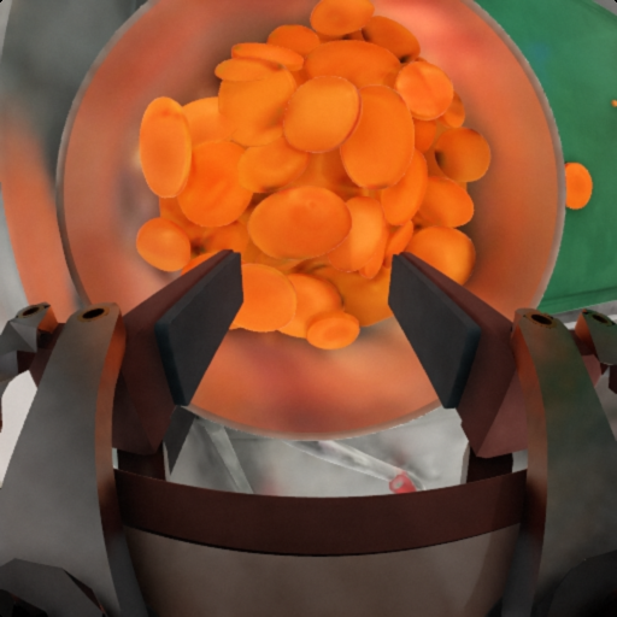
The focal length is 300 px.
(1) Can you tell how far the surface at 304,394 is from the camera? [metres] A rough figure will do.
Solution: approx. 0.16m
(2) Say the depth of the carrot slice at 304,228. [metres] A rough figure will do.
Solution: approx. 0.13m
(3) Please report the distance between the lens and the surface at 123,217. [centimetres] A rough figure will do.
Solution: approx. 14cm
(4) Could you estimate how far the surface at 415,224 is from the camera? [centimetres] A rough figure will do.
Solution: approx. 16cm
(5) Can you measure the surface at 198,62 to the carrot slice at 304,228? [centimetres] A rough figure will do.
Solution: approx. 11cm
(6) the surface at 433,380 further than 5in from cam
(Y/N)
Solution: N
